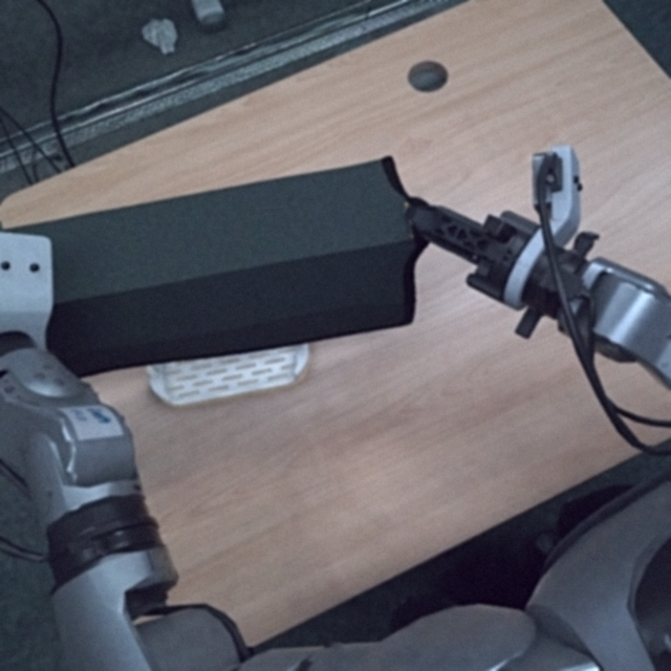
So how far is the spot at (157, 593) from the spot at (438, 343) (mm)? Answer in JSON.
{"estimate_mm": 453}
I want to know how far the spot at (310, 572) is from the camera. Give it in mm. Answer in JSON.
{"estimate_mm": 718}
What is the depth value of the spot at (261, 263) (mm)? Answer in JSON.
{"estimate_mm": 613}
